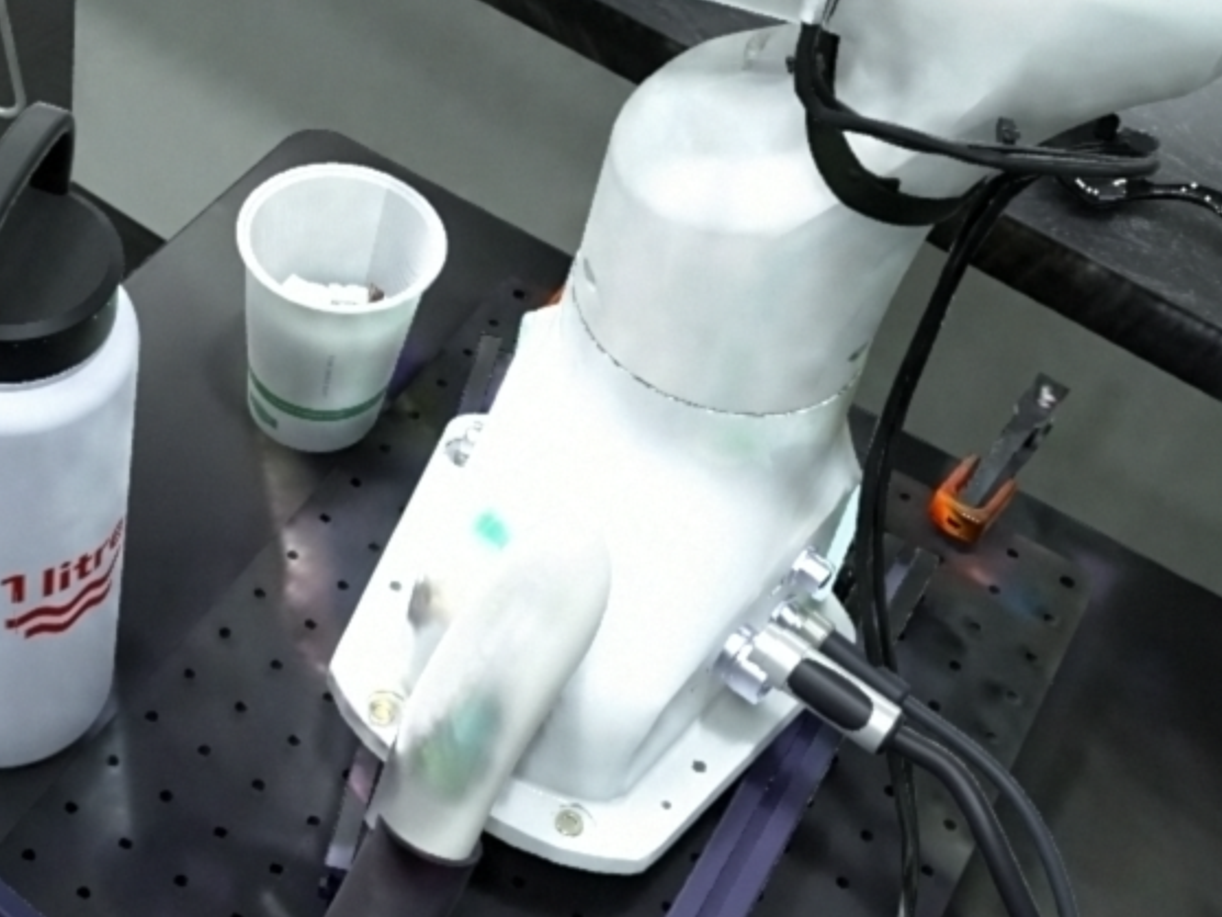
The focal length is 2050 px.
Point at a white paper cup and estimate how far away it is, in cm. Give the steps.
Pixel: (297, 345)
Opposite edges: (341, 165), (341, 446)
Size in pixels = 446 - 165 = 281 px
Physical size ≈ 12.9 cm
Distance from the camera = focal length × physical size / size in pixels = 2050 × 12.9 / 281 = 94.1 cm
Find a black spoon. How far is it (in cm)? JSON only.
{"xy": [1111, 191], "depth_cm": 99.8}
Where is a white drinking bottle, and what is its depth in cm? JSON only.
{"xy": [25, 450], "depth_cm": 66.9}
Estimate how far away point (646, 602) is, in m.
0.718
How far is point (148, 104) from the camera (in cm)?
222.1
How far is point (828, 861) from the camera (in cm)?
79.6
